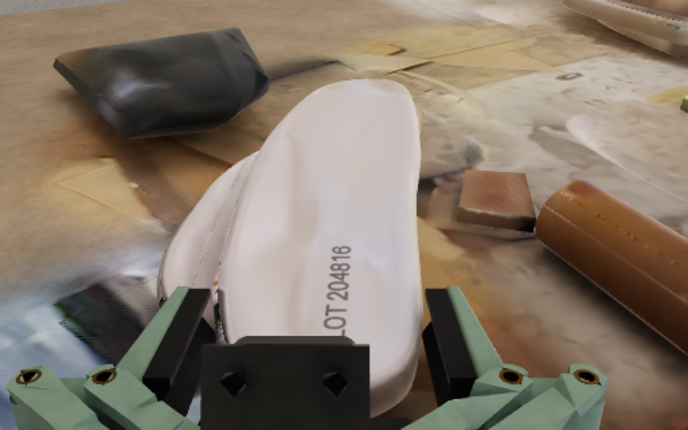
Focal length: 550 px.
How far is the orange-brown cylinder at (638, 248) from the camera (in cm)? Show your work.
Actual span ≈ 4.0 cm
Edge pixels: (605, 292), (659, 222)
Span in pixels = √((659 - 605)² + (292 - 222)²) = 88 px
Depth = focal length · actual span / span in pixels = 550 · 4.0 / 88 = 25.0 cm
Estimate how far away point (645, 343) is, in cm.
24.6
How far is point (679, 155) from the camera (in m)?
0.404
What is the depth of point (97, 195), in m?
0.353
